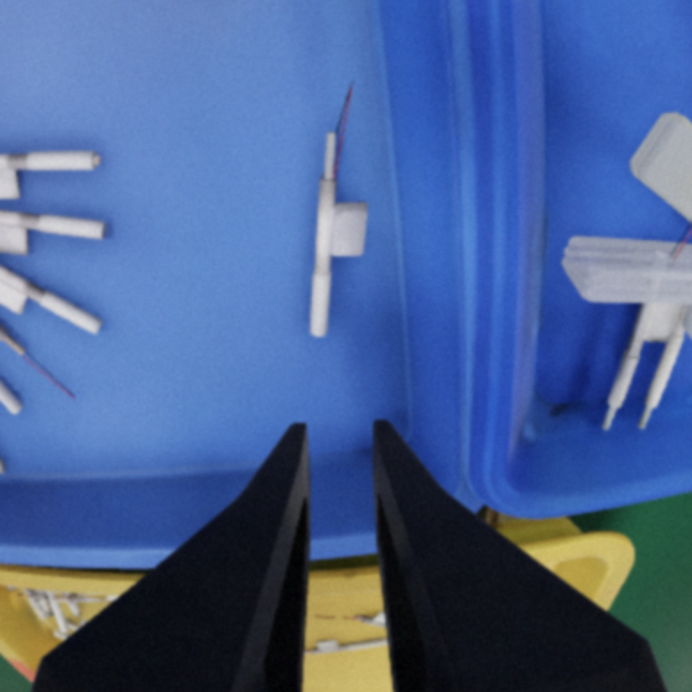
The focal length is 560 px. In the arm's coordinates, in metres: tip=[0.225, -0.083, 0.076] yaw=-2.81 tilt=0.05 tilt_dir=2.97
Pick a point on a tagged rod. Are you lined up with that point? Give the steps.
Tagged rod: pixel (350, 235)
Spot straight below the gripper: (328, 300)
Offset right in the image: about 0.007 m
Offset up in the image: about 0.022 m
Image right, in the arm's axes = (cos(yaw), sin(yaw)) = (cos(-2.81), sin(-2.81)) = (-0.946, -0.326)
Image up, in the arm's axes = (-sin(yaw), cos(yaw)) = (0.326, -0.946)
Move = offset right * image right + offset up * image up = 0.007 * (-0.946, -0.326) + 0.022 * (0.326, -0.946) = (0.001, -0.023) m
New position = tip + move = (0.225, -0.083) + (0.001, -0.023) = (0.226, -0.106) m
Distance to move = sqrt(0.001^2 + (-0.023)^2) = 0.023 m
Lined up (within 0.02 m)? 0.023 >= 0.02, so no
